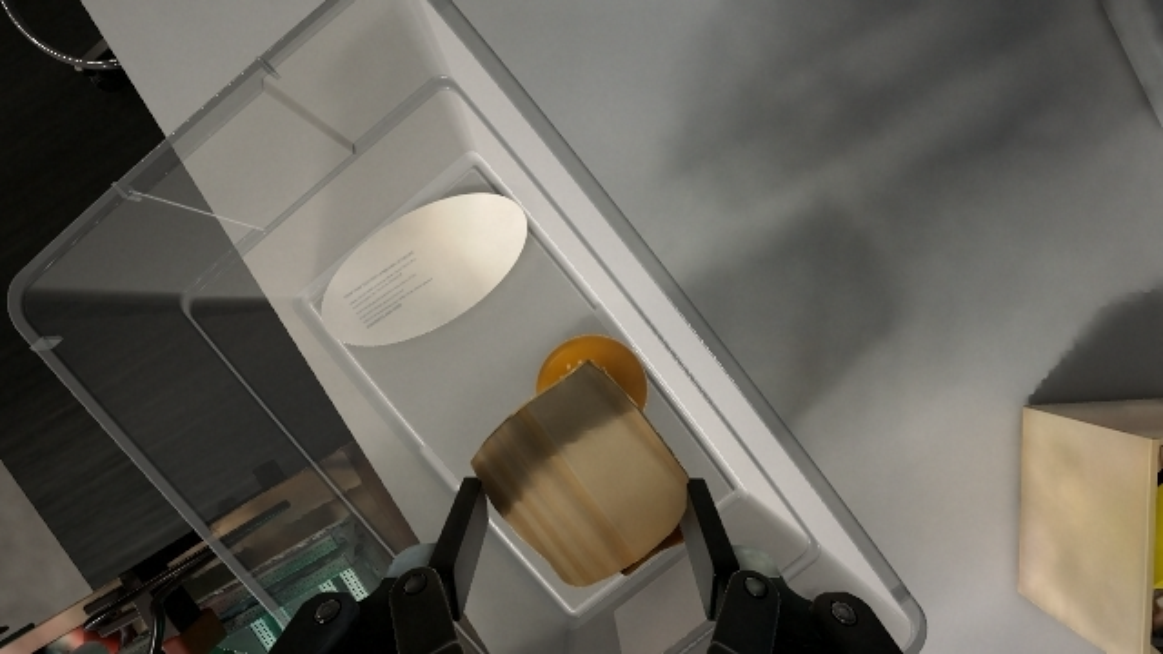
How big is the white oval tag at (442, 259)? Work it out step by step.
Actual size ≈ 14.5 cm
Opposite edges: (321, 320), (526, 218)
Size in the image = √((526 − 321)² + (320 − 218)²) = 229 px
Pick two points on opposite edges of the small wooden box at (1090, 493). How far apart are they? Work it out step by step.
Actual size ≈ 14.0 cm
Opposite edges: (1090, 401), (1090, 642)
Size in the image = 642 − 401 = 241 px
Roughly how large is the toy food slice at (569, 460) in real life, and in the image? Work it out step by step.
Actual size ≈ 6.8 cm
Opposite edges: (523, 405), (647, 554)
Size in the image = √((647 − 523)² + (554 − 405)²) = 194 px
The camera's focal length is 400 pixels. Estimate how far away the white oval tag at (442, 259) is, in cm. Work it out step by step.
Depth = focal length × actual size ÷ size in the image = 400 × 14.5 ÷ 229 = 25.3 cm
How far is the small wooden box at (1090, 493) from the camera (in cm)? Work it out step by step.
Depth = focal length × actual size ÷ size in the image = 400 × 14.0 ÷ 241 = 23.2 cm
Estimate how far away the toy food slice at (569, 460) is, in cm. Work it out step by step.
Depth = focal length × actual size ÷ size in the image = 400 × 6.8 ÷ 194 = 14.0 cm
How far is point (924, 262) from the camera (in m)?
0.260
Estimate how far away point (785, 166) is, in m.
0.255
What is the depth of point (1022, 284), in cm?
26.1
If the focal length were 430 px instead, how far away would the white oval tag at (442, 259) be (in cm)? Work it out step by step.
Depth = focal length × actual size ÷ size in the image = 430 × 14.5 ÷ 229 = 27.2 cm
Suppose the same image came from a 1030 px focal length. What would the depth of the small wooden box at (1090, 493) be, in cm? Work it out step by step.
Depth = focal length × actual size ÷ size in the image = 1030 × 14.0 ÷ 241 = 59.8 cm
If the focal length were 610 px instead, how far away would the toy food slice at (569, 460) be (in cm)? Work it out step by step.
Depth = focal length × actual size ÷ size in the image = 610 × 6.8 ÷ 194 = 21.4 cm
